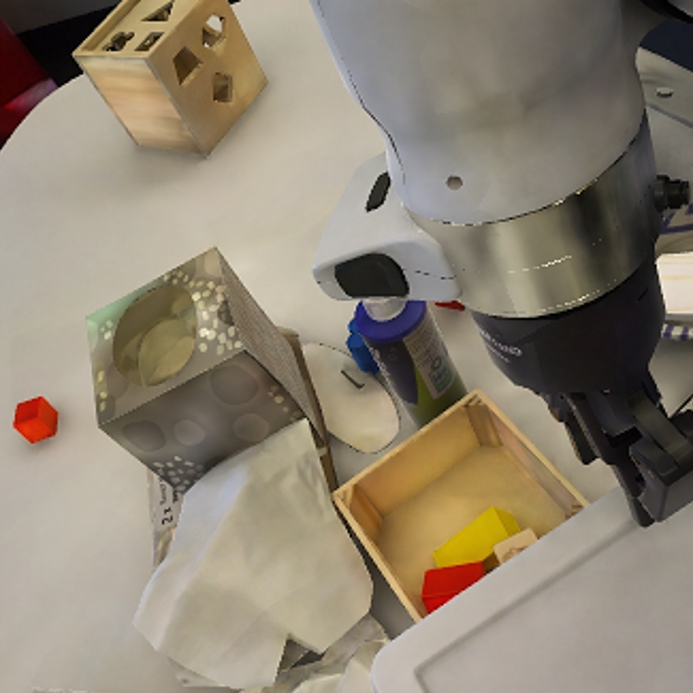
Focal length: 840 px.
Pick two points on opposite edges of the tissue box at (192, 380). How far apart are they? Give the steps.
Physical size ≈ 14.0 cm
Edges: (157, 279), (221, 462)
Size in pixels = √((221 - 157)² + (462 - 279)²) = 194 px
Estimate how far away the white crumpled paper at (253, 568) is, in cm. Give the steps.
Physical size ≈ 15.5 cm
Edges: (147, 638), (336, 514)
Size in pixels = √((336 - 147)² + (638 - 514)²) = 226 px
Depth = focal length × physical size / size in pixels = 840 × 15.5 / 226 = 57.6 cm
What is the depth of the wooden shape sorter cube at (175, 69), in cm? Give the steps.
Physical size ≈ 19.7 cm
Edges: (113, 115), (240, 23)
Size in pixels = √((240 - 113)² + (115 - 23)²) = 157 px
Depth = focal length × physical size / size in pixels = 840 × 19.7 / 157 = 105.4 cm
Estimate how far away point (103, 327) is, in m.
0.605
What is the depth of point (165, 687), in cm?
62.5
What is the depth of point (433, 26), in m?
0.217
